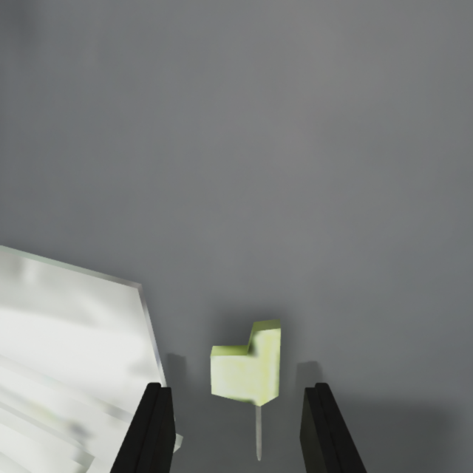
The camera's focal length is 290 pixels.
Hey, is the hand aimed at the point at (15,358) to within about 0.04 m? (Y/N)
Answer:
N
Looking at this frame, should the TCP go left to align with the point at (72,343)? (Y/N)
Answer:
Y
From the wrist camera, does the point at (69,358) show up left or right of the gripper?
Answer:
Confirmed: left.
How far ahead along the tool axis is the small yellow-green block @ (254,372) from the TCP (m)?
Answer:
0.011 m or so.
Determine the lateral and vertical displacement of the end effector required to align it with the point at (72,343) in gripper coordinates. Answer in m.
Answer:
Move the gripper 0.060 m left and 0.010 m up.
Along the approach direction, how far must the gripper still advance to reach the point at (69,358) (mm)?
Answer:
Around 20 mm to go.
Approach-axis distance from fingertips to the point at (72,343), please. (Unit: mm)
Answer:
20 mm from the fingertips.
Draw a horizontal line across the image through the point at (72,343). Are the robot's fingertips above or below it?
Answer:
In the image, the robot's fingertips are below the point at (72,343).
